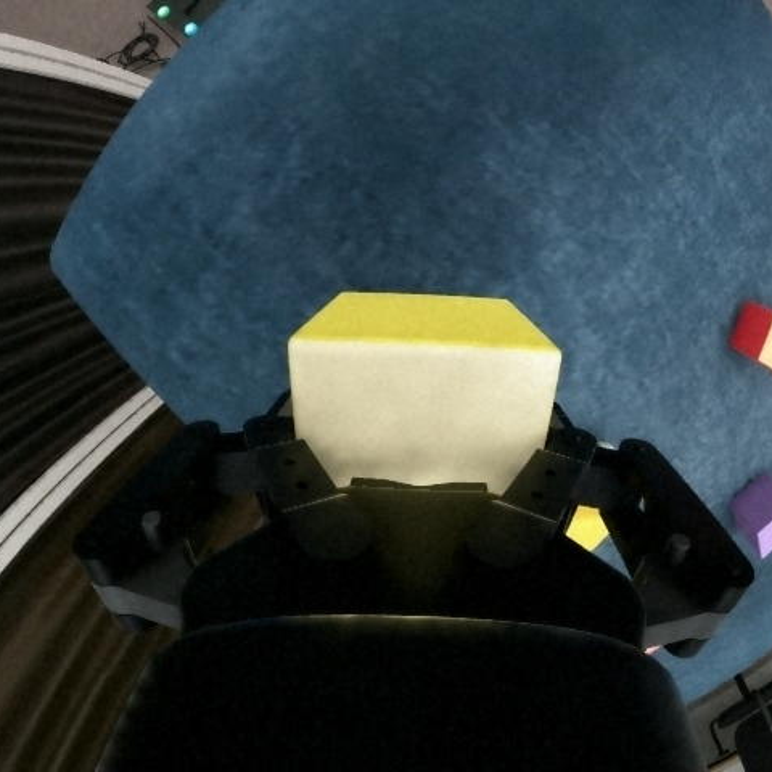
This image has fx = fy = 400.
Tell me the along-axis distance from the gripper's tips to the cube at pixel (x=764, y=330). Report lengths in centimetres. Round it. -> 7 centimetres.
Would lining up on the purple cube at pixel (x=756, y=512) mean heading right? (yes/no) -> Yes.
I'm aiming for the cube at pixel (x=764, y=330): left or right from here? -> Right.
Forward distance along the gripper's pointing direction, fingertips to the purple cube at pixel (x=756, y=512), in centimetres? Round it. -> 7 centimetres.
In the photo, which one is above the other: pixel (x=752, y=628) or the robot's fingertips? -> The robot's fingertips.
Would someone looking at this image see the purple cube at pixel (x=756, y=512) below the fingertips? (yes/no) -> Yes.
